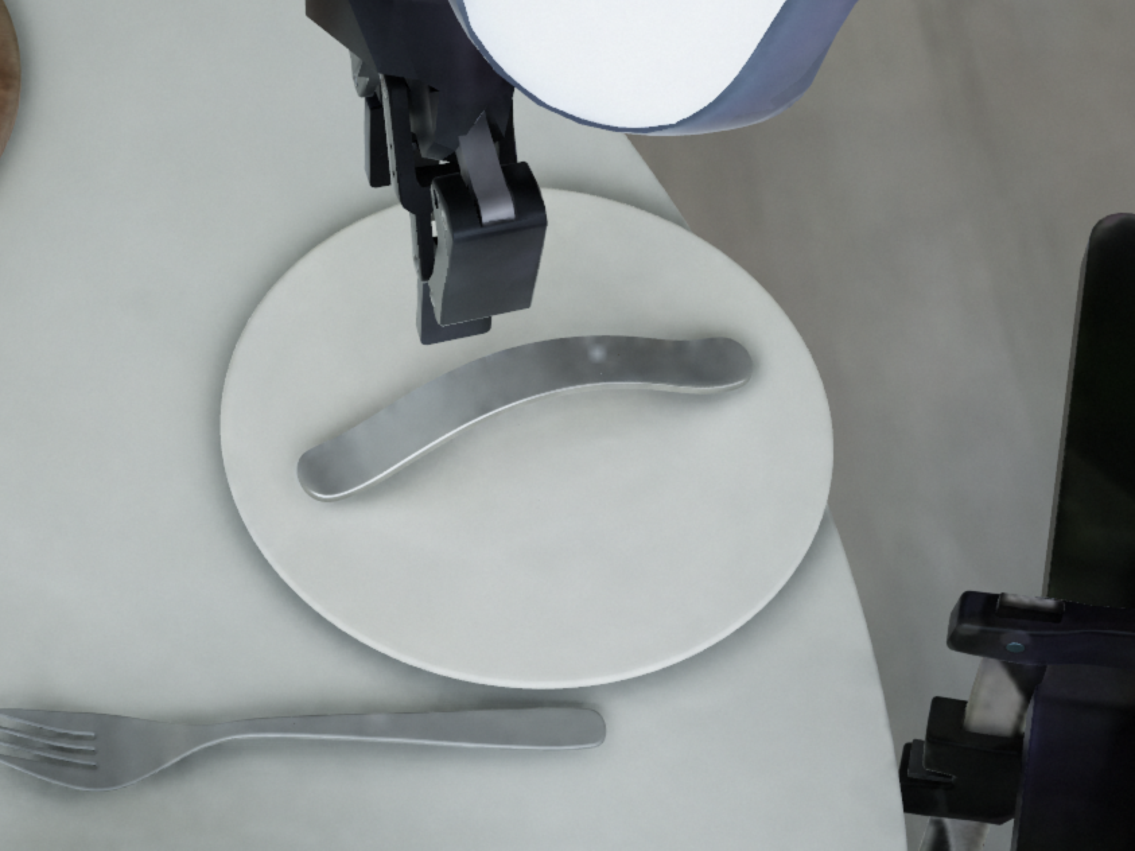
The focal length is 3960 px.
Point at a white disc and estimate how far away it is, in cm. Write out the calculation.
Location: (389, 486)
Edges: (226, 475), (828, 406)
Size in pixels = √((828 - 226)² + (475 - 406)²) = 606 px
Physical size ≈ 20.1 cm
Depth = focal length · physical size / size in pixels = 3960 · 20.1 / 606 = 131.3 cm
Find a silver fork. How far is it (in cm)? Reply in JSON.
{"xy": [528, 729], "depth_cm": 124.2}
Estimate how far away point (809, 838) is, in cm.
123.0
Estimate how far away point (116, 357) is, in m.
1.323
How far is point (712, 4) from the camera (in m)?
0.853
